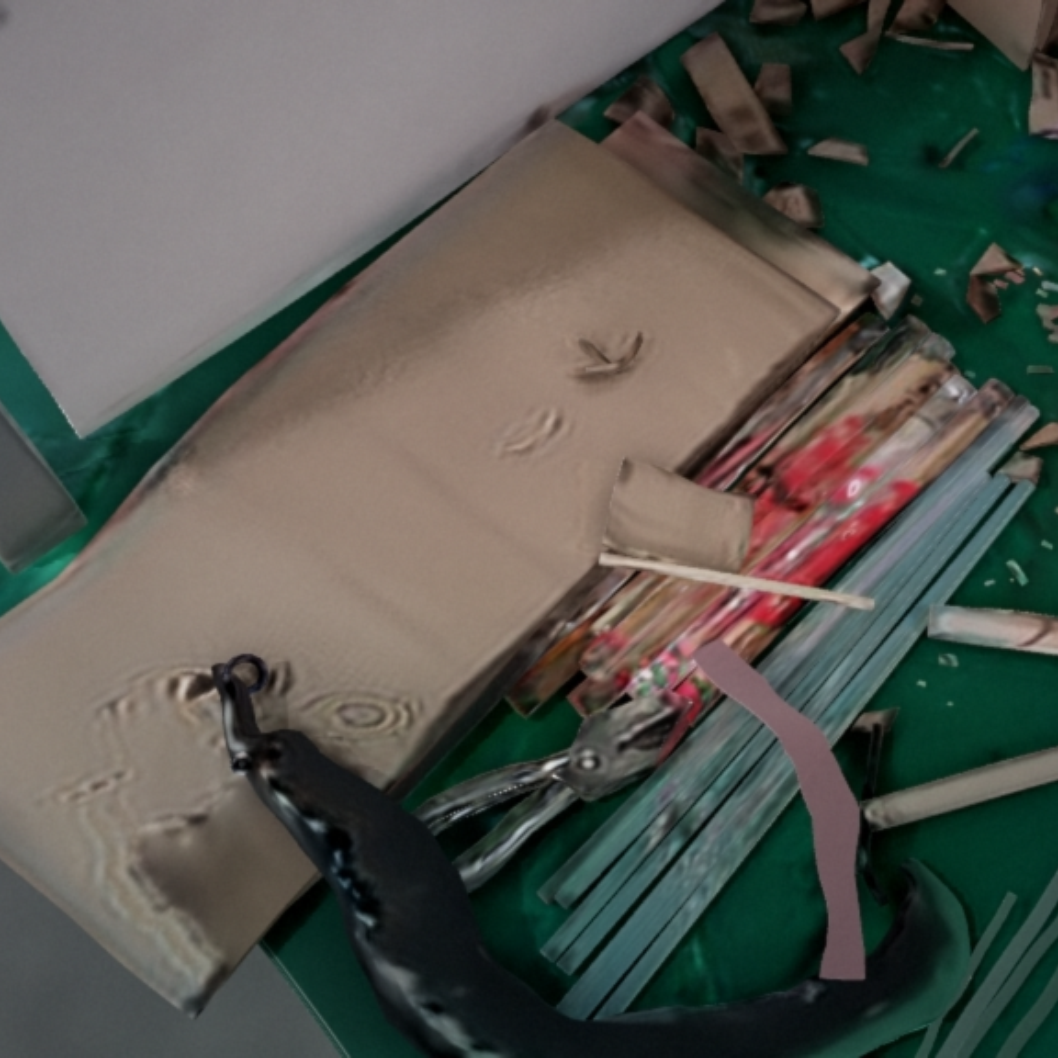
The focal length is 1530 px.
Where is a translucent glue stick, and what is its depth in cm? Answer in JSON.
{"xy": [645, 869], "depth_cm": 61.3}
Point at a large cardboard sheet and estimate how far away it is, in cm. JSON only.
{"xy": [436, 373], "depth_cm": 70.7}
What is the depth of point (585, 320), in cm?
71.3
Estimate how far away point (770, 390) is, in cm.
70.2
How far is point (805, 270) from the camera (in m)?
0.730
